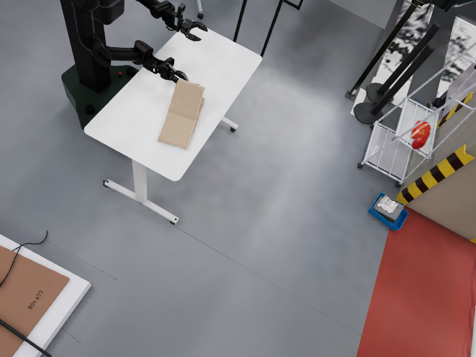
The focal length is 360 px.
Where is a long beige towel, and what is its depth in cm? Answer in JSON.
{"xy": [182, 103], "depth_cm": 206.7}
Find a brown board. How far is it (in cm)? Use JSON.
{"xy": [25, 286], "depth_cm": 212.2}
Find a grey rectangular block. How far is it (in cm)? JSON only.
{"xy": [392, 217], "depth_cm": 294.8}
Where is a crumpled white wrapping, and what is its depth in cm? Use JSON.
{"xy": [383, 202], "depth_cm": 304.2}
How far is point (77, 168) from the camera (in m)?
2.66
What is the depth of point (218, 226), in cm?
268.8
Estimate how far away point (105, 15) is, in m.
1.97
